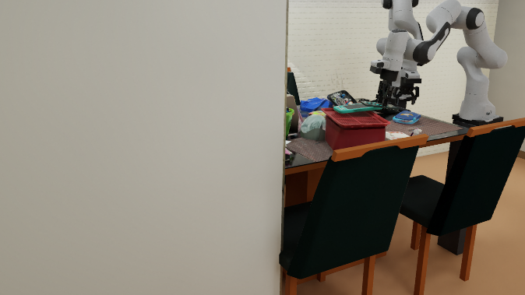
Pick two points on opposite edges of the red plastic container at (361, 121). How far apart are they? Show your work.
Physical size ≈ 26.0 cm
Edge pixels: (329, 117), (388, 121)
Size in the image = √((388 − 329)² + (121 − 117)²) = 59 px
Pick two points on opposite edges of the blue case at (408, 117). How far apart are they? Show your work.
Physical size ≈ 12.2 cm
Edge pixels: (395, 115), (418, 119)
Size in the image = √((418 − 395)² + (119 − 115)²) = 23 px
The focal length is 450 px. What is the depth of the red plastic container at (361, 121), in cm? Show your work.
Distance = focal length × physical size ÷ size in the image = 450 × 26.0 ÷ 59 = 198.3 cm
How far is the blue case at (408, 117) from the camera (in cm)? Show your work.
Distance = focal length × physical size ÷ size in the image = 450 × 12.2 ÷ 23 = 238.7 cm
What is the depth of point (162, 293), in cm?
159.6
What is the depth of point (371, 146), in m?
1.569
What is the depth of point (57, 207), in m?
1.353
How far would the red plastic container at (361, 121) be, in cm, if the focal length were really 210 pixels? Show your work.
Distance = focal length × physical size ÷ size in the image = 210 × 26.0 ÷ 59 = 92.5 cm
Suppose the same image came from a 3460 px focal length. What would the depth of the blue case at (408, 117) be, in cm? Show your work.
Distance = focal length × physical size ÷ size in the image = 3460 × 12.2 ÷ 23 = 1835.3 cm
